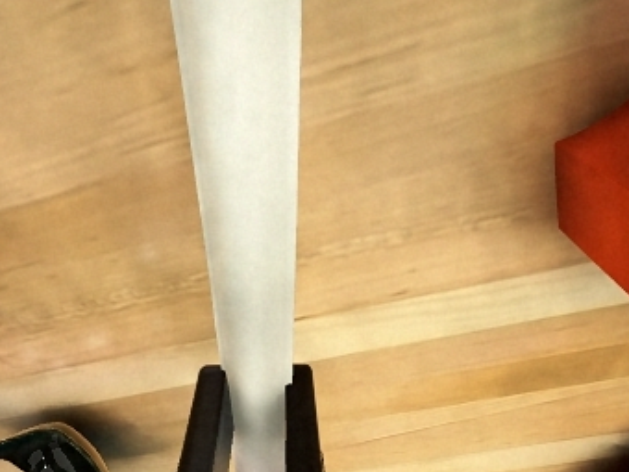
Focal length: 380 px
<question>Camera-to-wrapped straw near (246, 78) range?
A: 8 inches
B: 4 inches
C: 2 inches</question>
<answer>C</answer>
<question>Quick check: how far is the black spoon near (58, 469) from the wrapped straw near (246, 78)?
A: 5 inches
B: 9 inches
C: 2 inches</question>
<answer>B</answer>
<question>Estimate depth: the surface at (563, 339).
A: 7 inches
B: 3 inches</question>
<answer>A</answer>
<question>In terms of distance from the camera, by what margin does the surface at (552, 456) exceed the surface at (419, 160)?
A: 5 inches
B: 7 inches
C: 10 inches
D: 14 inches</question>
<answer>A</answer>
<question>what is distance of the black spoon near (58, 469) to the camera
A: 14 inches
B: 26 inches
C: 8 inches
D: 47 inches</question>
<answer>C</answer>
<question>Which lies at the greater depth: the surface at (58, 228) or the surface at (326, 19)?
A: the surface at (58, 228)
B: the surface at (326, 19)</question>
<answer>A</answer>
